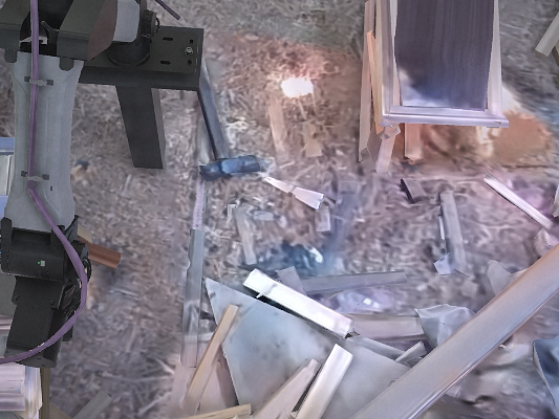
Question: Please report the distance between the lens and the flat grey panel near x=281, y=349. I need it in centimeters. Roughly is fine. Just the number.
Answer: 141

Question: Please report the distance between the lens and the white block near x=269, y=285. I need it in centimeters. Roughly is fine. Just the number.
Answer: 147

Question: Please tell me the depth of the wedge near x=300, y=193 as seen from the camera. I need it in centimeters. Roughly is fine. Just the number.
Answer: 157

